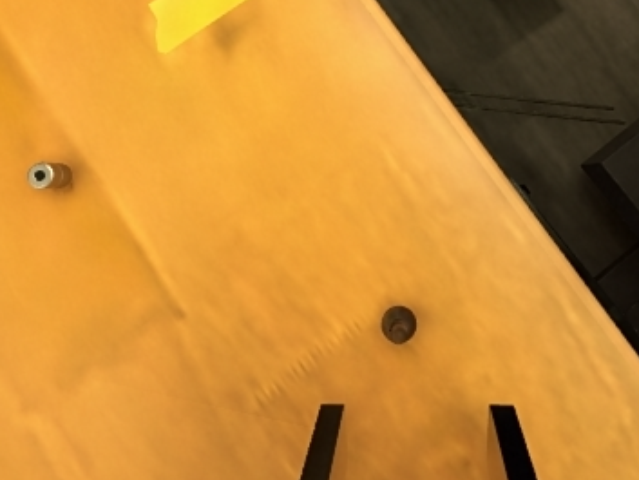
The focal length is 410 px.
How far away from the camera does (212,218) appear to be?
199 millimetres

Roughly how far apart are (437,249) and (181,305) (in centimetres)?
11.3

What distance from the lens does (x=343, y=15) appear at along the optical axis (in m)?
0.172

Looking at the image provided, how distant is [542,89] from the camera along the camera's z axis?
2.596 feet

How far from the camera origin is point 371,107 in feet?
0.577

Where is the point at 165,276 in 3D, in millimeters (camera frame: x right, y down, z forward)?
(-60, 9, 207)

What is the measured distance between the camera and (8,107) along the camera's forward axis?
21.1cm

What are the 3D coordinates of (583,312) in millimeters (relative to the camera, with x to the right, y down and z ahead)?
(118, 29, 170)

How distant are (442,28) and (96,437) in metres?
0.900

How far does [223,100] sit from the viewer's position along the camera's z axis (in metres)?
0.190

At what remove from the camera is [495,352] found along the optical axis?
0.595 feet

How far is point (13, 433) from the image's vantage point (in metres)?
0.230

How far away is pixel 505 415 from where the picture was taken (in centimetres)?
11.9

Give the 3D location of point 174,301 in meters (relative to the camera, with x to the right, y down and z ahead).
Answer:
(-0.055, 0.020, 0.208)

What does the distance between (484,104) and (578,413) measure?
2.618 feet

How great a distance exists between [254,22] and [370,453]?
194 mm

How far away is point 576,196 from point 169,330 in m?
0.889
